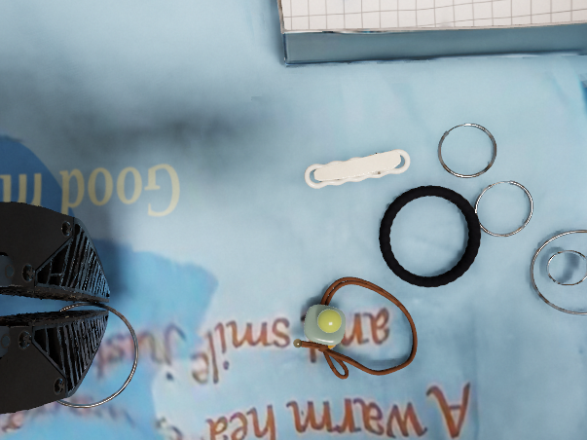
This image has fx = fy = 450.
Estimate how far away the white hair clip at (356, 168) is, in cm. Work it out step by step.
Physical span ≈ 5.8 cm
Edges: (304, 178), (409, 159)
Span in pixels = √((409 - 304)² + (178 - 159)²) = 107 px
Depth = focal length × physical span / span in pixels = 450 × 5.8 / 107 = 24.4 cm
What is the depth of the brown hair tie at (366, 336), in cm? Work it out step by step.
Physical span ≈ 5.8 cm
Edges: (319, 303), (407, 365)
Span in pixels = √((407 - 319)² + (365 - 303)²) = 108 px
Depth = focal length × physical span / span in pixels = 450 × 5.8 / 108 = 24.2 cm
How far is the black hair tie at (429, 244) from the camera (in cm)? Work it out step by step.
Physical span ≈ 5.5 cm
Edges: (429, 184), (429, 287)
Span in pixels = 287 - 184 = 103 px
Depth = focal length × physical span / span in pixels = 450 × 5.5 / 103 = 24.0 cm
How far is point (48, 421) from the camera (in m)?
0.234
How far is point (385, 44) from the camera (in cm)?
22.5
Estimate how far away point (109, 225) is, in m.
0.246
